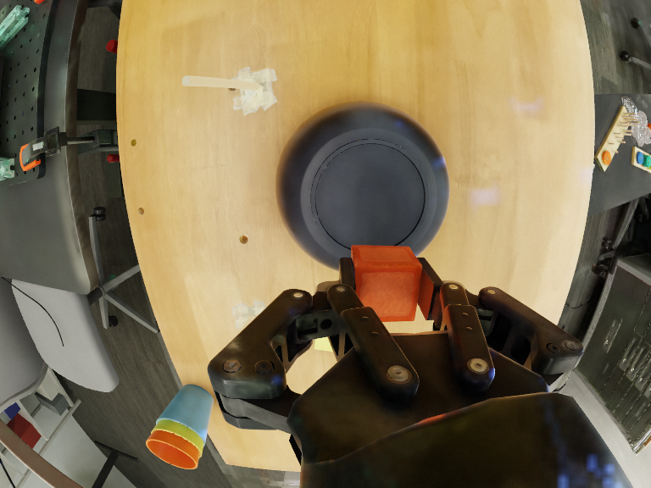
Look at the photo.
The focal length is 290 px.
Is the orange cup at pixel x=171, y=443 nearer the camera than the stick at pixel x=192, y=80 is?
No

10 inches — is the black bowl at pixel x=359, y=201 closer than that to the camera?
Yes

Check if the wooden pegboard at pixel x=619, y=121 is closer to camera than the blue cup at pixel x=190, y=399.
No

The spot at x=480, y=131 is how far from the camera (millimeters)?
250 millimeters

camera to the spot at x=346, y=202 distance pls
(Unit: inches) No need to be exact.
8 inches

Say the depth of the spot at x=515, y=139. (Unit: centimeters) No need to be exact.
25 centimeters

